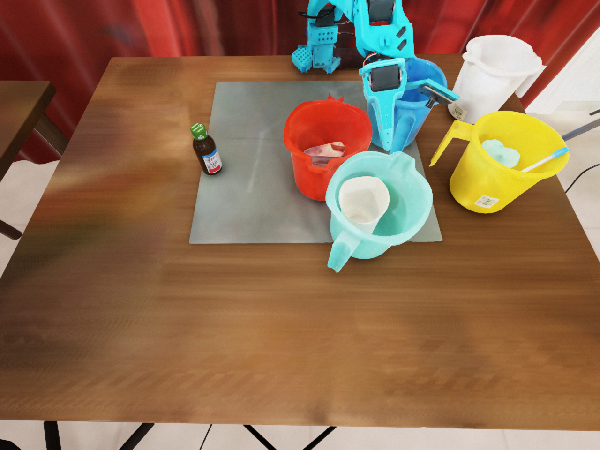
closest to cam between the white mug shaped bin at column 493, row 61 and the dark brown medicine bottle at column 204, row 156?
The dark brown medicine bottle

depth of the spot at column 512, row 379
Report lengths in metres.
0.378 m

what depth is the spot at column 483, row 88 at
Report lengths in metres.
0.526 m

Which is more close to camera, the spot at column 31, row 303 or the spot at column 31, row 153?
The spot at column 31, row 303

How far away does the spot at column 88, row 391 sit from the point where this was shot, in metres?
0.370 m

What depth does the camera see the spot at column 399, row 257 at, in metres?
0.460 m

